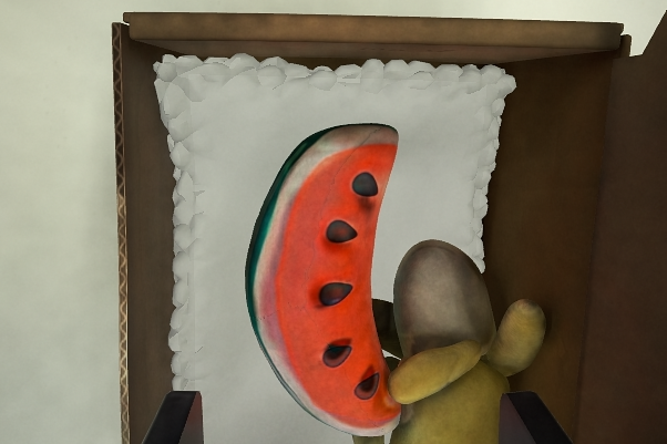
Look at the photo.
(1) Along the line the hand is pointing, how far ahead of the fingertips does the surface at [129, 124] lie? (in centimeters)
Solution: 6.4
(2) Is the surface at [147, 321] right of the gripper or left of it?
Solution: left
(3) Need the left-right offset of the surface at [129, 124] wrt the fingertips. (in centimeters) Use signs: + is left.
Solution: +6.6
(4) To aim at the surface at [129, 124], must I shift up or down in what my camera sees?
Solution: up
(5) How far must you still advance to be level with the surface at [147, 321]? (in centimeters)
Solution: 8.0
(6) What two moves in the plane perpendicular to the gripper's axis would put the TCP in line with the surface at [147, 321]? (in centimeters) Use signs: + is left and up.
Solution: +6.9, -1.7
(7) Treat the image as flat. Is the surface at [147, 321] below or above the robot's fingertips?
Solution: above
